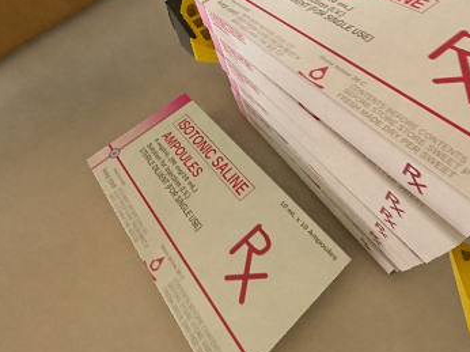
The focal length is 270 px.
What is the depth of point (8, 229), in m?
0.276
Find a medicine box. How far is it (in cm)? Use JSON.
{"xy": [408, 238], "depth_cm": 14.4}
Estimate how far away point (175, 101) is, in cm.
27.9
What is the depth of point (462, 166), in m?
0.100
